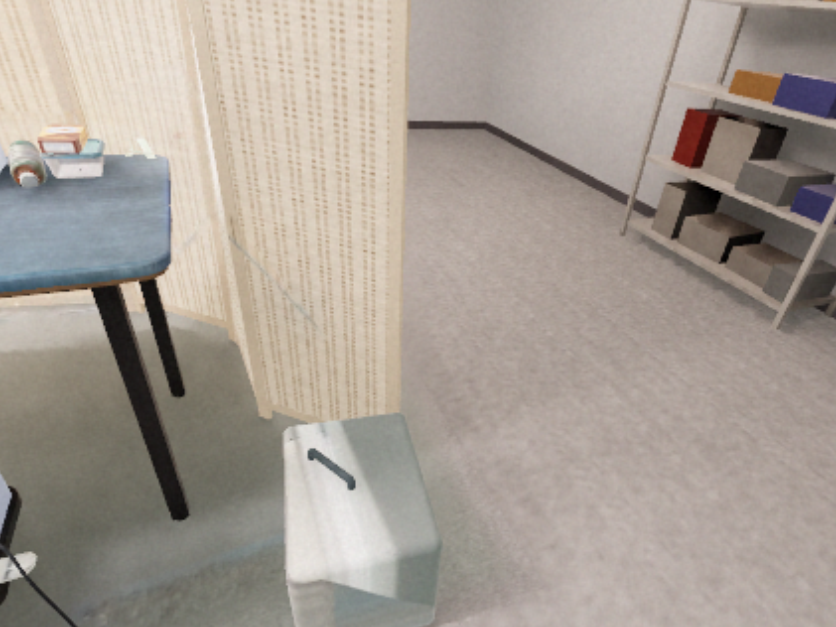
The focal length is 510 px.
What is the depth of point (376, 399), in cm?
146.3
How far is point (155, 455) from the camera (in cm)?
119.6
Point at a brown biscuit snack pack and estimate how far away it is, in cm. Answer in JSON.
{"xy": [48, 135], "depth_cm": 116.0}
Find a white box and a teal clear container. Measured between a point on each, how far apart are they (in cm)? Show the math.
White box: at (378, 499), depth ≈ 108.2 cm
Teal clear container: at (78, 169), depth ≈ 118.7 cm
Offset across the image ≈ 102.8 cm
Depth offset = 118.7 - 108.2 = 10.5 cm
Straight-line distance = sqrt(offset across the image^2 + depth offset^2) = sqrt(102.8^2 + 10.5^2) = 103.3 cm
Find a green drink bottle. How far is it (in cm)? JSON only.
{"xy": [24, 153], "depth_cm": 114.0}
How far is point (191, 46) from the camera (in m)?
1.493
